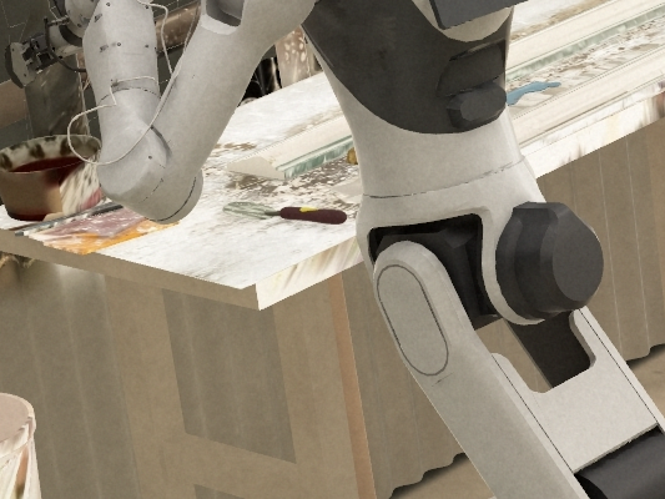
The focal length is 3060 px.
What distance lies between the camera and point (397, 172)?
404.1 centimetres

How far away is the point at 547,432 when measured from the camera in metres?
4.025

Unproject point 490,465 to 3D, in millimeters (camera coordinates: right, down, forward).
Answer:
(211, 288, 4077)

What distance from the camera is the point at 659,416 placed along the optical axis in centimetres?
413.4

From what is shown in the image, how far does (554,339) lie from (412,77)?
1.522ft

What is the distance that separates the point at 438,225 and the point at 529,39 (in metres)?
0.907

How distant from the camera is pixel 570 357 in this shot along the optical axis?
13.795 ft

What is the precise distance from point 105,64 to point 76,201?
55.1cm

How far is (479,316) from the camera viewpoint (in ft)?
13.351

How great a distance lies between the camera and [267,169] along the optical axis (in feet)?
14.883

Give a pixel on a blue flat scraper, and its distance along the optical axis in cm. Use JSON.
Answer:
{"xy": [514, 97], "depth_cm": 474.1}

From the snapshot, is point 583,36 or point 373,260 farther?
point 583,36

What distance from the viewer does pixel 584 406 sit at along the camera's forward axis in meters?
4.079

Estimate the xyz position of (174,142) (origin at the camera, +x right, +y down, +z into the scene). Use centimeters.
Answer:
(-20.0, -13.5, 386.6)

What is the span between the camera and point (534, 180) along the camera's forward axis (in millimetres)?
4096

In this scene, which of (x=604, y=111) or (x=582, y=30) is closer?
(x=604, y=111)

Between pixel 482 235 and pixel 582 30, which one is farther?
pixel 582 30

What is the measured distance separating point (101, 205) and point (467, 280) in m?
0.694

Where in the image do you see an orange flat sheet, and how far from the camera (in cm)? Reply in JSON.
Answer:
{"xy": [94, 245], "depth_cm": 434.5}
